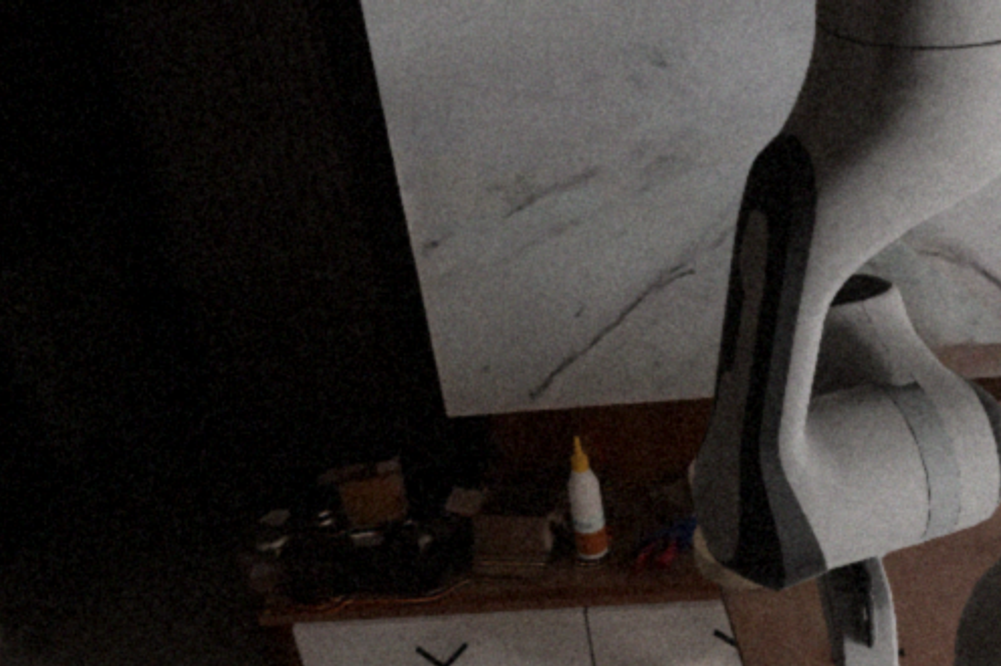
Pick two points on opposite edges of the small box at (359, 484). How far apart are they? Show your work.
True size ≈ 11.6 cm
Endpoints: (356, 462), (366, 522)
Apparent size = √((366 − 356)² + (522 − 462)²) = 61 px
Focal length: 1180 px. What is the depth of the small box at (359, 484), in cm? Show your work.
Depth = focal length × true size ÷ apparent size = 1180 × 11.6 ÷ 61 = 224.4 cm
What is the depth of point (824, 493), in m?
0.62
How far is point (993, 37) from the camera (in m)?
0.50
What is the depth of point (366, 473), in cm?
225.6
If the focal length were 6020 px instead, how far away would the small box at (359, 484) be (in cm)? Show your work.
Depth = focal length × true size ÷ apparent size = 6020 × 11.6 ÷ 61 = 1144.8 cm
